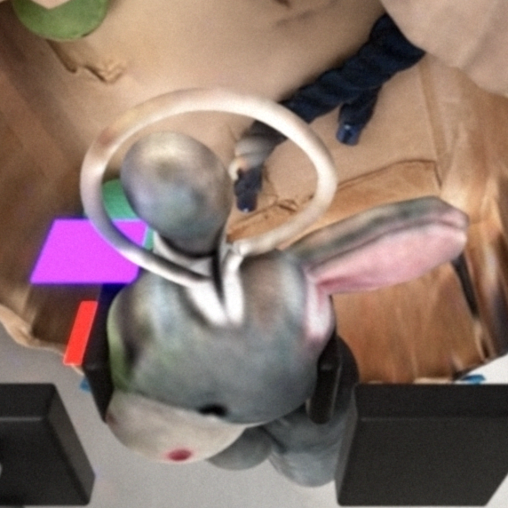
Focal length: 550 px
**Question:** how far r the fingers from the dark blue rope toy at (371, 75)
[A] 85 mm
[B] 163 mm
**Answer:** [B]

